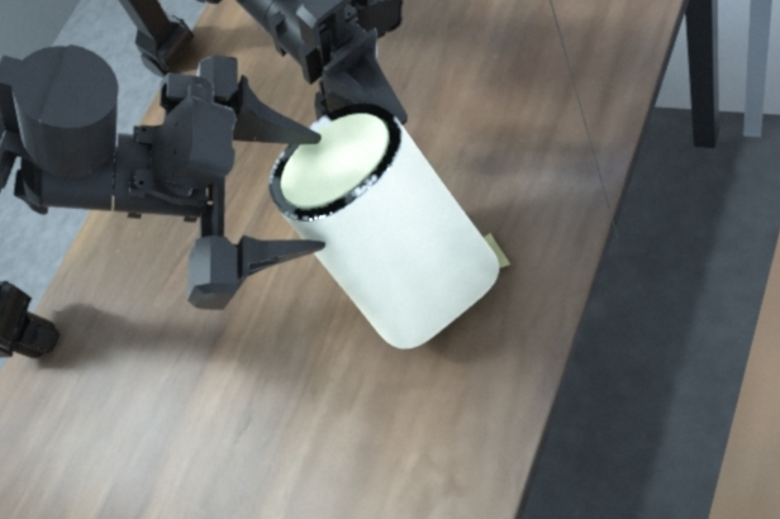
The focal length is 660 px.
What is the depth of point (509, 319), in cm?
62.5
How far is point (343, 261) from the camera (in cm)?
52.5
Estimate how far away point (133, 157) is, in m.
0.456
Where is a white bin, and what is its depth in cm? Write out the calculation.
Location: (404, 272)
Edge pixels: (326, 268), (438, 177)
Span in the image = √((438 − 326)² + (268 − 177)²) = 144 px
Real span ≈ 11.6 cm
Distance from the camera = focal length × real span / span in the image = 660 × 11.6 / 144 = 53.2 cm
